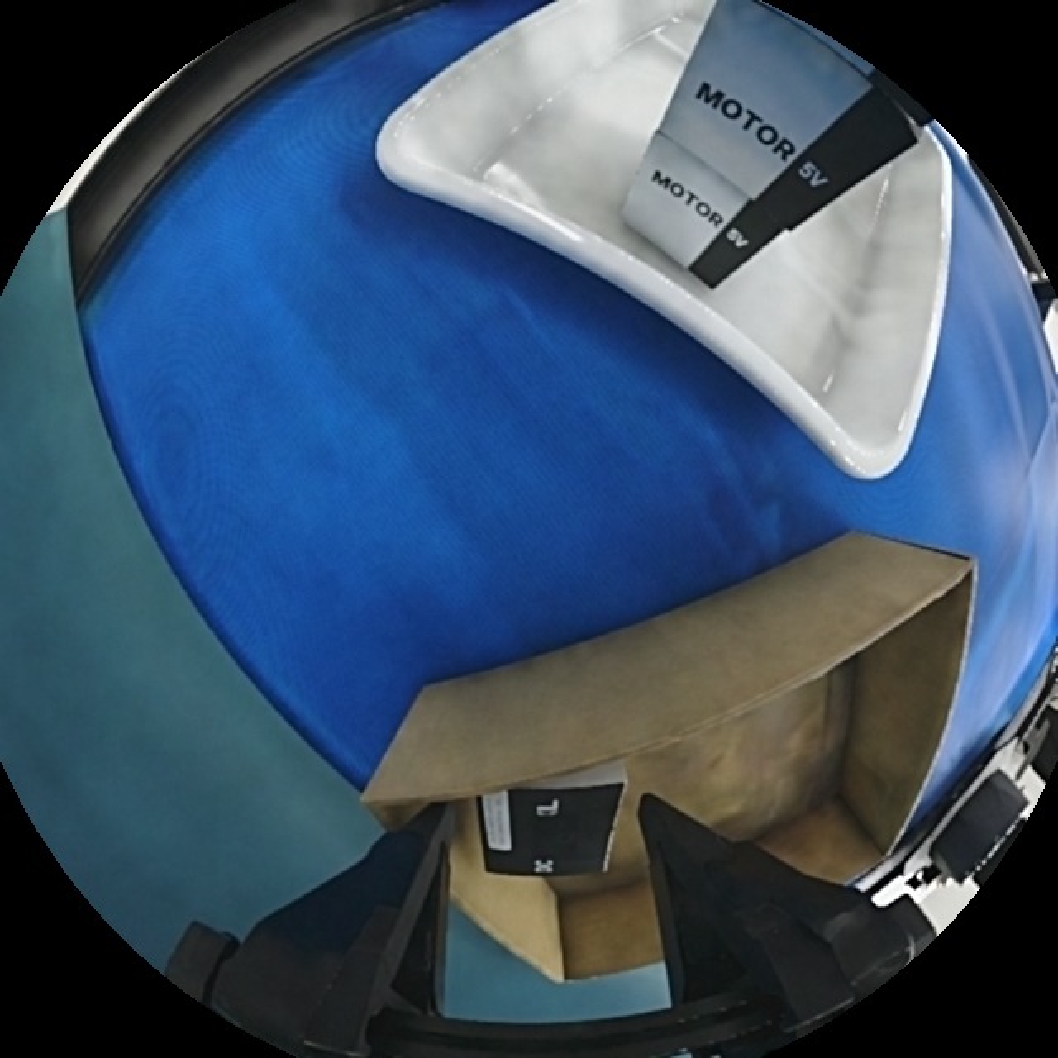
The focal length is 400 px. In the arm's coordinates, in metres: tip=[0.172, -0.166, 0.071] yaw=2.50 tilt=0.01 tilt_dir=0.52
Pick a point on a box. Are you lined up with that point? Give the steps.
Box: pixel (665, 184)
Where the gripper would land: (543, 716)
Gap right in the picture ~ 0.037 m
Gap up in the picture ~ 0.199 m
Picture right, in the arm's axes = (cos(yaw), sin(yaw)) = (cos(2.50), sin(2.50)) = (-0.801, 0.598)
Picture up, in the arm's axes = (-sin(yaw), cos(yaw)) = (-0.598, -0.801)
Move = gap right * picture right + gap up * picture up = 0.037 * (-0.801, 0.598) + 0.199 * (-0.598, -0.801) = (-0.149, -0.137) m
Goal = tip + move = (0.172, -0.166) + (-0.149, -0.137) = (0.023, -0.303) m
Distance to move = sqrt((-0.149)**2 + (-0.137)**2) = 0.202 m
Lined up (within 0.02 m)? 0.202 >= 0.02, so no
